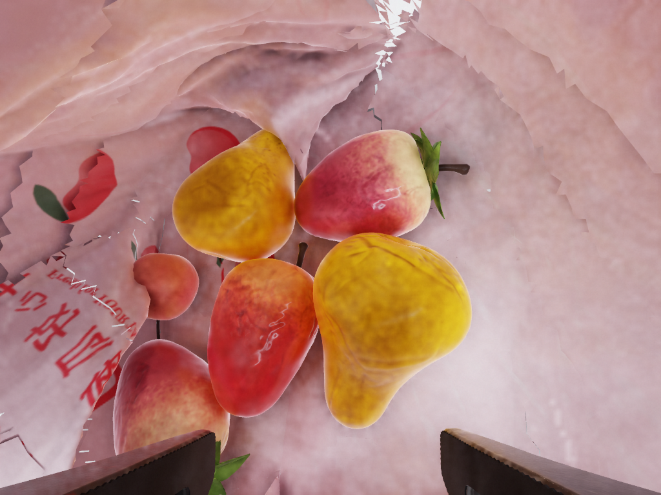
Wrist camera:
Behind the yellow fake pear located at (238, 195), at a greater camera distance, sits the small orange fake fruit located at (170, 271), by 22 mm.
From the viewpoint of this photo, the yellow fake fruit located at (365, 325) is 92 mm away.
The camera is separated from the point at (305, 333) by 126 mm.
Measured from the camera, the red fake fruit located at (278, 293) is 122 mm away.
From where the picture was taken, the point at (385, 193) is about 122 mm away.
